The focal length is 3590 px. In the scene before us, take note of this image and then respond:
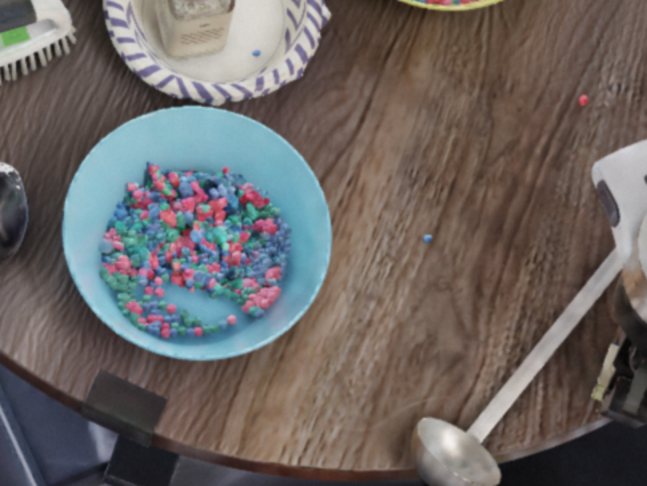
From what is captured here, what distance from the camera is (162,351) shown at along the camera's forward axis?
2305 millimetres

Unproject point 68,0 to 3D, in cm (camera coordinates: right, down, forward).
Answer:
(-17.4, -16.5, 245.4)

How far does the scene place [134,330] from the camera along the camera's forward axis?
2348 millimetres

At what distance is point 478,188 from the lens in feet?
8.016

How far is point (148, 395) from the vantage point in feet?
7.753

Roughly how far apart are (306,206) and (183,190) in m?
0.083

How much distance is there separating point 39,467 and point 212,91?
0.491m

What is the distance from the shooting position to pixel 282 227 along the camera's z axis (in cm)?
239.1

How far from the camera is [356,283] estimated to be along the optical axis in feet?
7.904

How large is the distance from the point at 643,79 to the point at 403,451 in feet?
1.062

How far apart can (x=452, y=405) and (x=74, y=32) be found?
0.363 m

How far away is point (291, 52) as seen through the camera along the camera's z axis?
242.1 cm

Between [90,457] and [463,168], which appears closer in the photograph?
[463,168]

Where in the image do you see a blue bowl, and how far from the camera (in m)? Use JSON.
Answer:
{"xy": [252, 143], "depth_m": 2.378}

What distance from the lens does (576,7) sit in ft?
8.199

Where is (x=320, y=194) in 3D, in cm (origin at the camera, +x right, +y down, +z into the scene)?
(-0.2, -3.2, 235.5)

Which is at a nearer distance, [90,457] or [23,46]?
[23,46]
